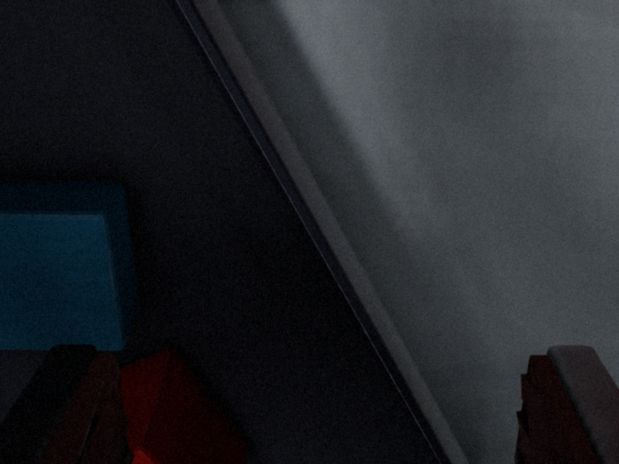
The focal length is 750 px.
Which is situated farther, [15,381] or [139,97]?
[15,381]

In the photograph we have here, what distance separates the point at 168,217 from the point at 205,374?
1.45 inches

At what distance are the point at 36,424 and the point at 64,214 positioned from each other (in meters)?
0.055

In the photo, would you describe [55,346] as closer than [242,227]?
Yes

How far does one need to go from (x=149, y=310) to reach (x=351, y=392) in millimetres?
45

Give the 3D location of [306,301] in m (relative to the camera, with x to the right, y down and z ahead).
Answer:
(-0.001, 0.014, 0.146)

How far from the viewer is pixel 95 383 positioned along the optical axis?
81mm

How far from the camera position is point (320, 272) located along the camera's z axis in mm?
143

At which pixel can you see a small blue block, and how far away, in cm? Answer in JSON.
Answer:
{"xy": [75, 248], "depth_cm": 12.5}

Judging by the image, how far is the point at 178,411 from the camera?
5.60 inches

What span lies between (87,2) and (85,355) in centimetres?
6.2

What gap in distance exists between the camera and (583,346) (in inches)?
3.34

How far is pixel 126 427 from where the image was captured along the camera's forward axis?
8.8cm

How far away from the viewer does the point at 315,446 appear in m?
0.164

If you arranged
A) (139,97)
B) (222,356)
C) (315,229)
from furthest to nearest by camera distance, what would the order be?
(222,356), (139,97), (315,229)

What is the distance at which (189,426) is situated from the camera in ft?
0.470

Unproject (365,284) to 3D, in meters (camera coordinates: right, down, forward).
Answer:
(0.009, 0.009, 0.125)

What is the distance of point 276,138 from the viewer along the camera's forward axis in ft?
0.326
